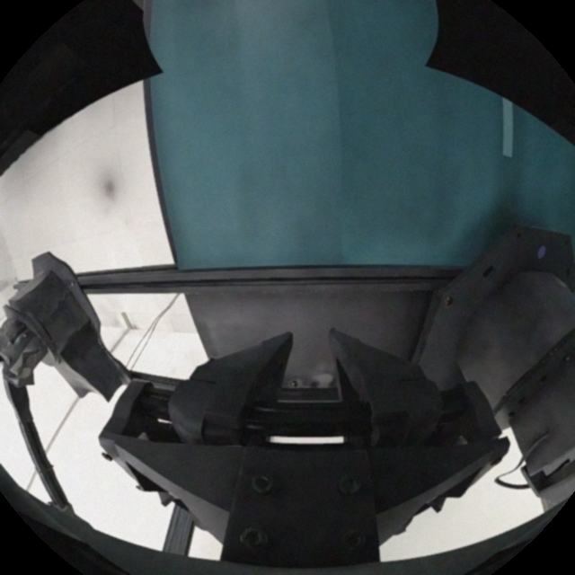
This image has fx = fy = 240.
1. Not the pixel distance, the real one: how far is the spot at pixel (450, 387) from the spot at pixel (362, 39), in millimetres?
323 mm.
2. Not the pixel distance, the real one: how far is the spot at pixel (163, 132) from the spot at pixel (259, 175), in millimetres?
84 mm.
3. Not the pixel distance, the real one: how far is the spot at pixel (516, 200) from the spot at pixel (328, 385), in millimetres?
285 mm.
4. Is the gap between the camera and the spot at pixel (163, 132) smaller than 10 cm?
Nope.
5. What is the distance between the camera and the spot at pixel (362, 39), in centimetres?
9.6 cm.
